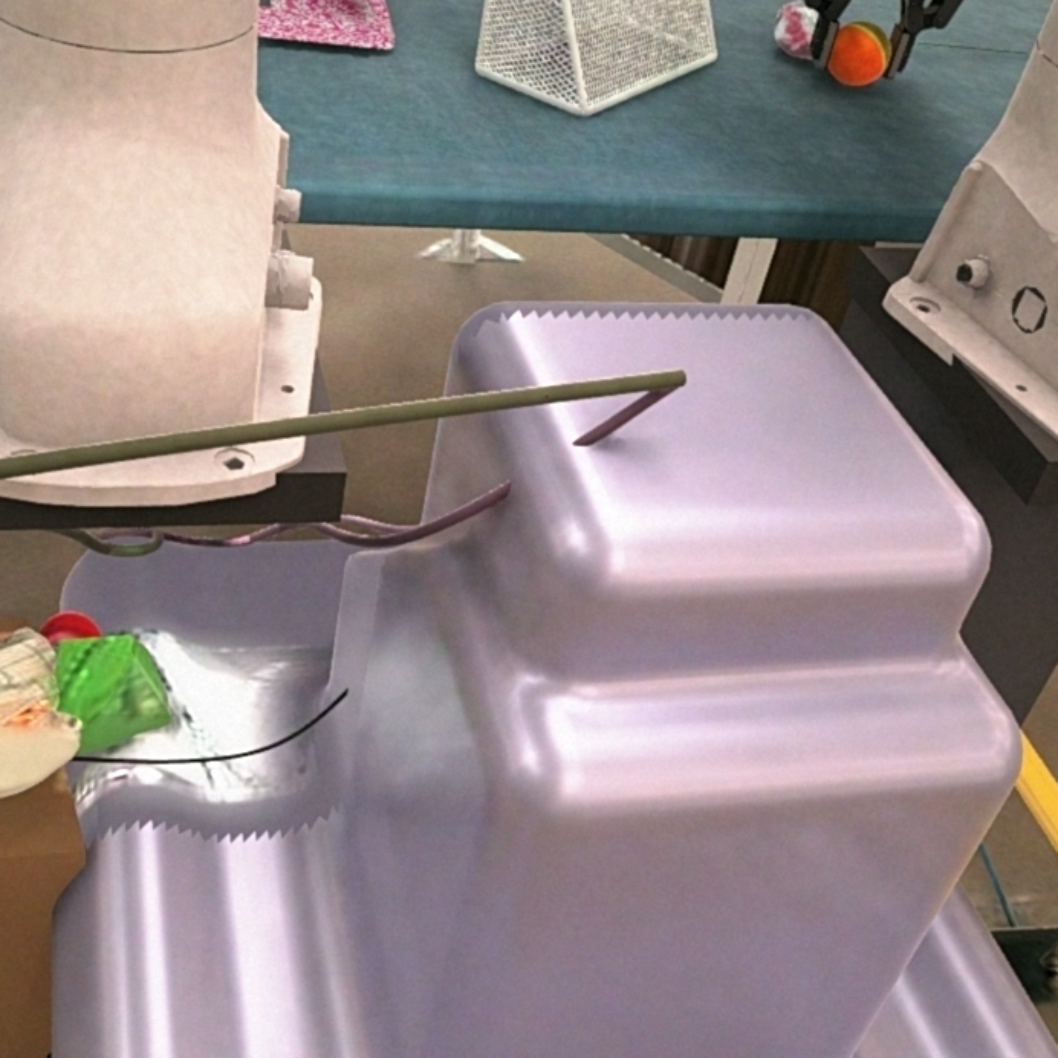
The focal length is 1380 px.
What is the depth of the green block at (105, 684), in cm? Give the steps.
True span ≈ 6.9 cm
Edges: (88, 638), (126, 739)
Apparent span = √((126 - 88)² + (739 - 638)²) = 108 px
Depth = focal length · true span / apparent span = 1380 · 6.9 / 108 = 88.2 cm
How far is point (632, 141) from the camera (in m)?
0.930
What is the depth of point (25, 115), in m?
0.532
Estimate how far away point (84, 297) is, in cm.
51.4
